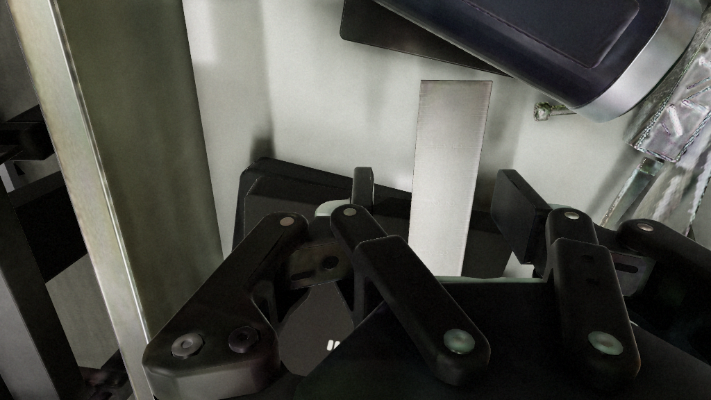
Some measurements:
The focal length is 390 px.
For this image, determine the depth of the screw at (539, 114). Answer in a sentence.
The distance from the camera to the screw at (539, 114) is 17.3 centimeters.
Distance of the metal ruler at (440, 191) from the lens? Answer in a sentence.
The metal ruler at (440, 191) sits 16.2 centimeters from the camera.
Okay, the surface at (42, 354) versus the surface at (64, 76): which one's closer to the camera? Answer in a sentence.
Depth-wise, of the surface at (42, 354) and the surface at (64, 76), the nearer is the surface at (64, 76).
